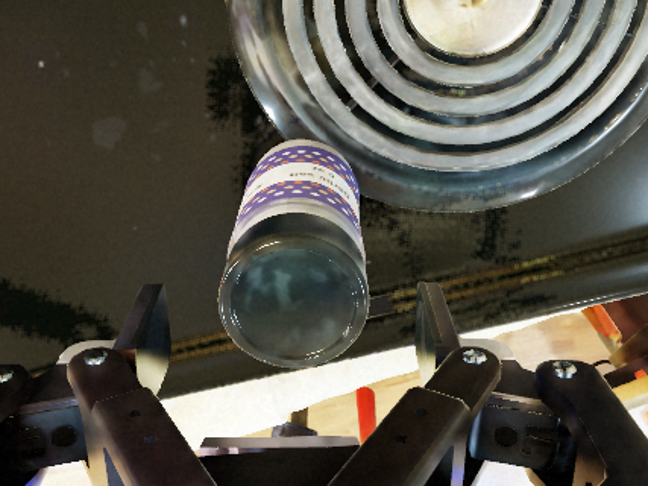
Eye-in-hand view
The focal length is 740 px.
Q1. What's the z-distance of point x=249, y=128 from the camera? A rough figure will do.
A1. 31 centimeters

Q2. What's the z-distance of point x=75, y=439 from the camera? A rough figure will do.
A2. 16 centimeters

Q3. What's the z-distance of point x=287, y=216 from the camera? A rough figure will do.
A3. 23 centimeters

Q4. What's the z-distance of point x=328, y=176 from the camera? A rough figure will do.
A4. 27 centimeters

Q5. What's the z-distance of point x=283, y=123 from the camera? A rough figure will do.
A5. 31 centimeters

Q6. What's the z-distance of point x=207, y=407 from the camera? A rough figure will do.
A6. 43 centimeters

